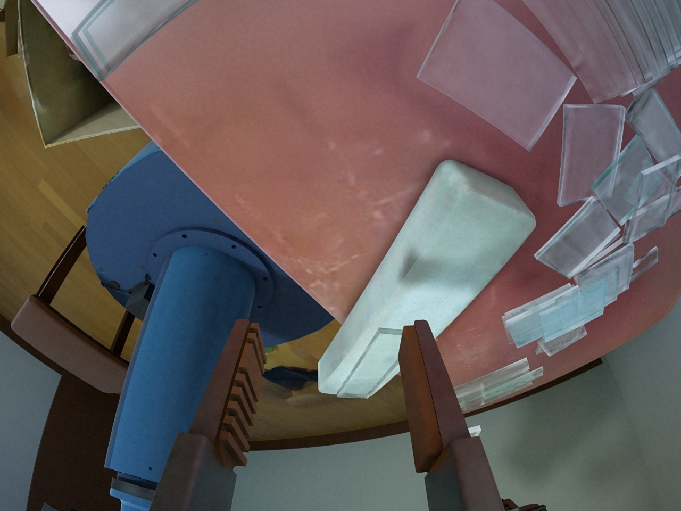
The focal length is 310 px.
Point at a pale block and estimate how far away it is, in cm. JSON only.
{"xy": [455, 221], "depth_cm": 11.6}
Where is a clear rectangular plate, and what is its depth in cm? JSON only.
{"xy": [644, 118], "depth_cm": 9.5}
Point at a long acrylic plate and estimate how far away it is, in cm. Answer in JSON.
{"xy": [536, 373], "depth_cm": 29.5}
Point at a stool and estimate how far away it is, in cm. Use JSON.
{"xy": [97, 373], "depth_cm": 57.2}
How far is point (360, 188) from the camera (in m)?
0.14
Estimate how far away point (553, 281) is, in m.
0.19
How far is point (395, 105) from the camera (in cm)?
11.2
